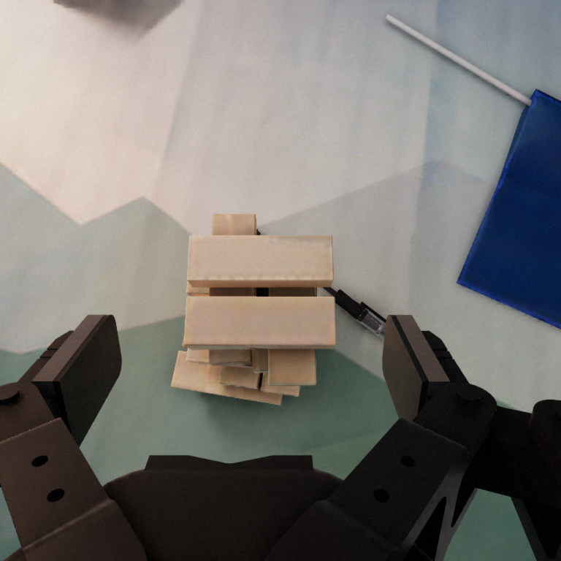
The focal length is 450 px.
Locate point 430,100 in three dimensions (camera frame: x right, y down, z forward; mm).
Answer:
(132, -159, 395)

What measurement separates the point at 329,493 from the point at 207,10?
45.5 centimetres

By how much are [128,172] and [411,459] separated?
35.6cm

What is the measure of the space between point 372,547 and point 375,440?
280 mm

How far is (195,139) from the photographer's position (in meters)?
0.384

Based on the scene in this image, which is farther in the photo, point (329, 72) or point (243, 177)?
point (329, 72)

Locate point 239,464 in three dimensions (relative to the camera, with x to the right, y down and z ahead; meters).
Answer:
(-0.008, 0.034, 0.083)

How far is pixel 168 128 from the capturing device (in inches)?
15.22

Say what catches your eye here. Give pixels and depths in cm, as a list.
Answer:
- small blue flag [510,265]: 35.3 cm
- wooden block [239,253]: 23.2 cm

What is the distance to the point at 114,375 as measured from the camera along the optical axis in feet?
0.460

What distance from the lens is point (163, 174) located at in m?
0.375

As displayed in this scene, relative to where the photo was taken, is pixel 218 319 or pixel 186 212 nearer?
pixel 218 319

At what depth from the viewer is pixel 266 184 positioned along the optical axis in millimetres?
373

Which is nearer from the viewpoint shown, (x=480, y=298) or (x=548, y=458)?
(x=548, y=458)

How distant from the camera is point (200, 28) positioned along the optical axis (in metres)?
0.414

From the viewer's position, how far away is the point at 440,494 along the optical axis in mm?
73

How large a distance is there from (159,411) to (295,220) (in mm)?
180

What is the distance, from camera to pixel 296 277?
0.228 meters
